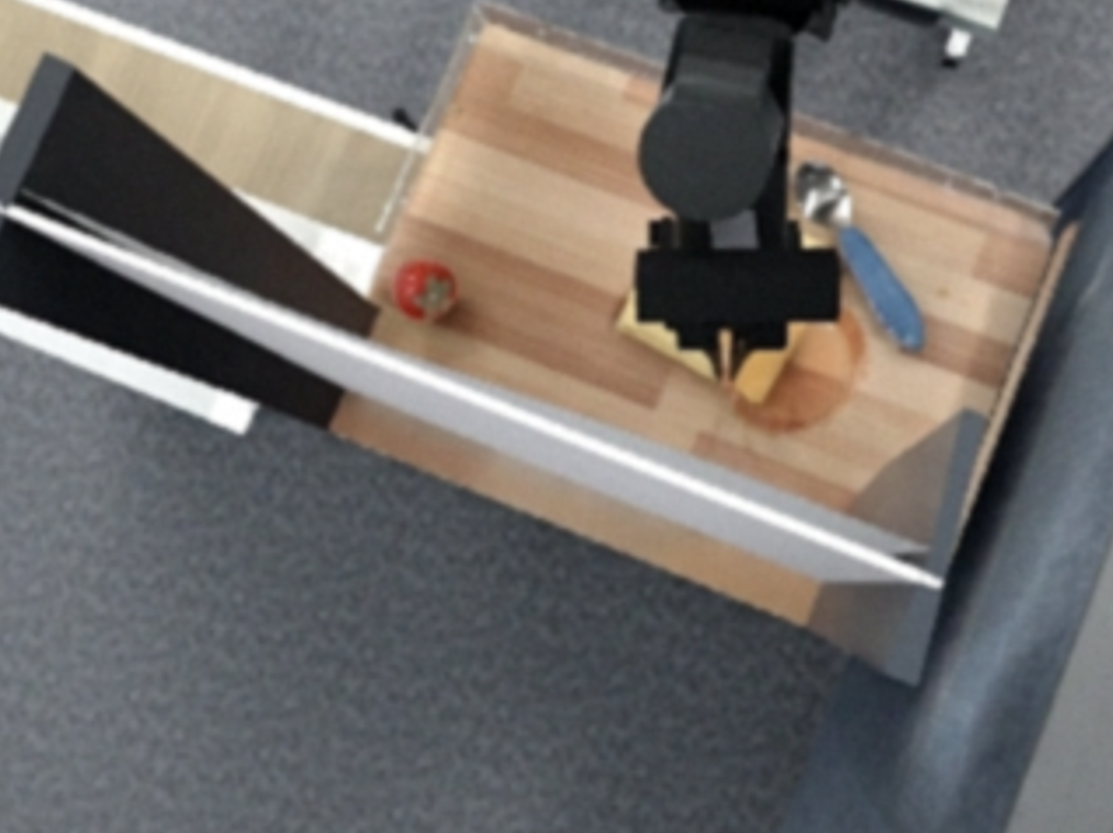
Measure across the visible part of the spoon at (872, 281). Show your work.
Physical size ≈ 13.9 cm
Opposite edges: (801, 161), (913, 349)
Size in pixels = √((913 − 801)² + (349 − 161)²) = 219 px
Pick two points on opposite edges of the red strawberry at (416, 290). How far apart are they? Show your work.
Physical size ≈ 4.1 cm
Opposite edges: (392, 290), (458, 290)
Size in pixels = 458 − 392 = 66 px
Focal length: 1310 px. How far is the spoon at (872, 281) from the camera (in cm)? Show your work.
Depth = focal length × physical size / size in pixels = 1310 × 13.9 / 219 = 83.1 cm
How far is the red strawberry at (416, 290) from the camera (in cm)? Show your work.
Depth = focal length × physical size / size in pixels = 1310 × 4.1 / 66 = 81.4 cm
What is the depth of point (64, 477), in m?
1.476
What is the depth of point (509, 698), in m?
1.408
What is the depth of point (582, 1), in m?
1.505
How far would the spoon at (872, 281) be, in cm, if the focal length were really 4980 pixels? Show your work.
Depth = focal length × physical size / size in pixels = 4980 × 13.9 / 219 = 316.1 cm
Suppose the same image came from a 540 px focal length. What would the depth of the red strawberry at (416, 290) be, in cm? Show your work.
Depth = focal length × physical size / size in pixels = 540 × 4.1 / 66 = 33.5 cm
